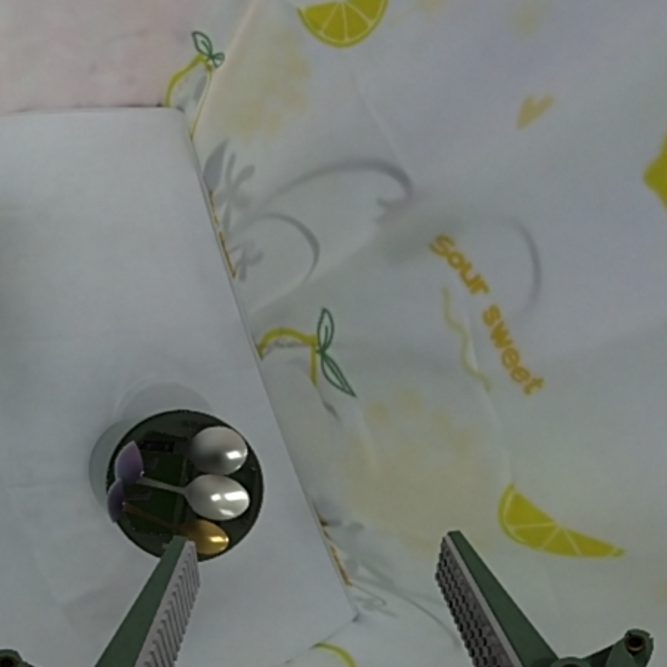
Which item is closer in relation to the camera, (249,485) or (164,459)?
(249,485)

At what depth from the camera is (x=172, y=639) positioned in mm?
98

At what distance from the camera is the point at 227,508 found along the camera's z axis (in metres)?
0.32

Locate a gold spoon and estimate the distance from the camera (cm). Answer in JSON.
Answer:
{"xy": [204, 537], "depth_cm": 29.9}

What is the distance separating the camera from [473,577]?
11.7 cm

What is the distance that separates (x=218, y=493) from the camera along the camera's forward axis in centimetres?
31.7

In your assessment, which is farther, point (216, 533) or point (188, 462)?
point (188, 462)

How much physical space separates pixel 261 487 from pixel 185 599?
0.903ft

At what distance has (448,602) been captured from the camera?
12.7cm

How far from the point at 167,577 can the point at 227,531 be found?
0.884 feet

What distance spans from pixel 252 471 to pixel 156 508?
6.07 inches

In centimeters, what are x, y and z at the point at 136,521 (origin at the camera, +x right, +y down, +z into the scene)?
(-21.6, 22.7, 42.4)

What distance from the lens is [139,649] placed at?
81 millimetres

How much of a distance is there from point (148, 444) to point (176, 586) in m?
0.33

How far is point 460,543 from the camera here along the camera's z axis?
13.5 cm

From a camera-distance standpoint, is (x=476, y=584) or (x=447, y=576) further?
(x=447, y=576)

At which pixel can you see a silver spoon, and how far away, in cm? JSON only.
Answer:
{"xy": [216, 448], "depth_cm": 32.4}

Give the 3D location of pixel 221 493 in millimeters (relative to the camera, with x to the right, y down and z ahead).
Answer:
(-86, 131, 318)

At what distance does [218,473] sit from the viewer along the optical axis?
0.32m
